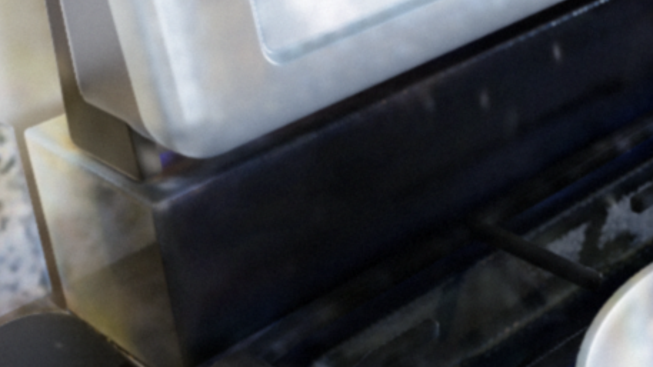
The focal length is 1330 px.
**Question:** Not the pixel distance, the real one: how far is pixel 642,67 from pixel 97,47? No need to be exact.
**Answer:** 0.38 meters.

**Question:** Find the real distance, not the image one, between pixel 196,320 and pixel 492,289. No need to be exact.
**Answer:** 0.16 meters.

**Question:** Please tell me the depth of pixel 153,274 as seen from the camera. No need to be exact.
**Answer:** 0.63 meters.

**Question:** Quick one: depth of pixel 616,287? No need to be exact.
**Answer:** 0.73 meters.

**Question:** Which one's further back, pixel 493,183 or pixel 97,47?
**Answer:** Pixel 493,183.

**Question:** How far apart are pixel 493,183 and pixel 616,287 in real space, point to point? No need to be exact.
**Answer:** 0.09 meters.

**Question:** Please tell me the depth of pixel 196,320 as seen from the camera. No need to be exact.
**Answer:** 0.64 meters.

